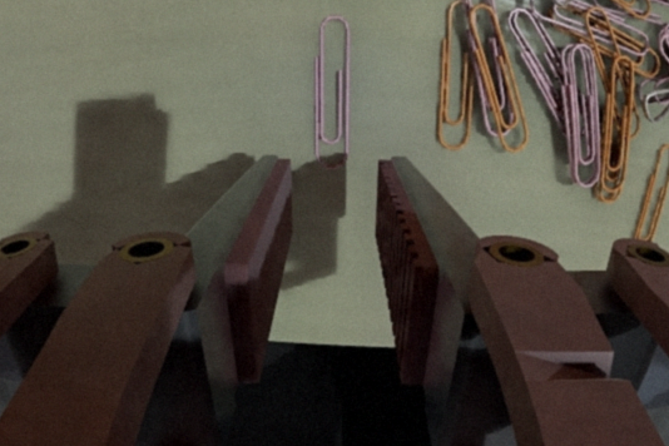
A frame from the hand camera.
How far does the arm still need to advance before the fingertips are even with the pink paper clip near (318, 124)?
roughly 3.4 cm
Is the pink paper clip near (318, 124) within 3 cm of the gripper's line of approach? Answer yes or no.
yes
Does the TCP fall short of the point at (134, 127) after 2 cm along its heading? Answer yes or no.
yes
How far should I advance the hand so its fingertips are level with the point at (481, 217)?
roughly 3.6 cm
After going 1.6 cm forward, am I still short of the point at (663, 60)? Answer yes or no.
yes
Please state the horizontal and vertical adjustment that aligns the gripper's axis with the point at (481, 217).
right 5.0 cm and down 1.8 cm
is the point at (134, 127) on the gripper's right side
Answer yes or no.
no
